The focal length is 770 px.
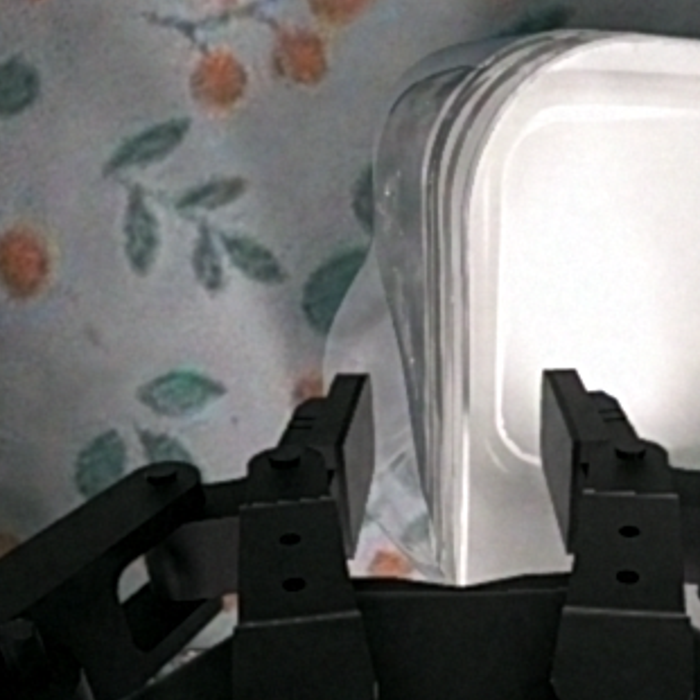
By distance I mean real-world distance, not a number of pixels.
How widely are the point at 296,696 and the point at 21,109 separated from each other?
10.08 inches

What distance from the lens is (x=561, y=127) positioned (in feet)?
0.75

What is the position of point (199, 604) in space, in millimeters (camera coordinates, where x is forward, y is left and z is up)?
(114, 24, -40)

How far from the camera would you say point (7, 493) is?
0.31m

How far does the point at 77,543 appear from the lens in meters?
0.10

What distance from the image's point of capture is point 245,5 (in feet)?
0.81

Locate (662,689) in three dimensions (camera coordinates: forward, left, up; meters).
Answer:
(0.054, -0.024, -0.028)

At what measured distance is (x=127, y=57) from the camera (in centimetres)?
25.2

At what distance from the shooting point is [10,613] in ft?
0.27

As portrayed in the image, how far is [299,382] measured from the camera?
0.29m

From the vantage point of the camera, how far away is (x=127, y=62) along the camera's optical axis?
252 mm

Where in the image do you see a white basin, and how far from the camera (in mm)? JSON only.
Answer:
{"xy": [421, 107], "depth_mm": 163}
